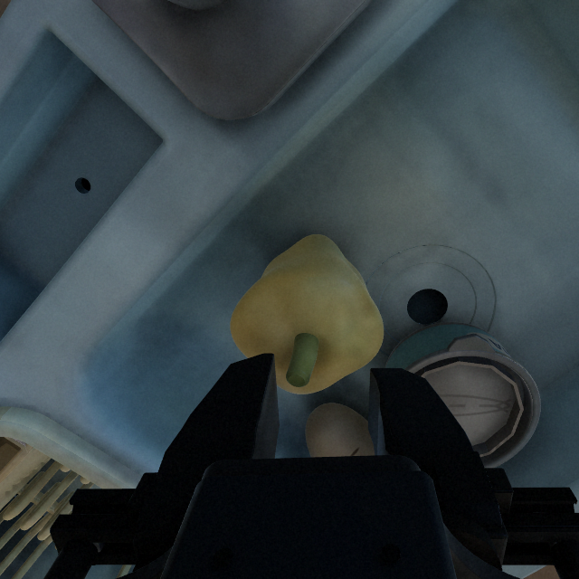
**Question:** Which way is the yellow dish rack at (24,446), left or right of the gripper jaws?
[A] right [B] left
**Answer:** B

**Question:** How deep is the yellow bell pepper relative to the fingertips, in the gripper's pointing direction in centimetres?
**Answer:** 2 centimetres

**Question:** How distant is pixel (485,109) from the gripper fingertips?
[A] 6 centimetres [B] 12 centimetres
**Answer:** B

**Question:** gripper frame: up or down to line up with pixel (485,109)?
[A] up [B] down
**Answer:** A

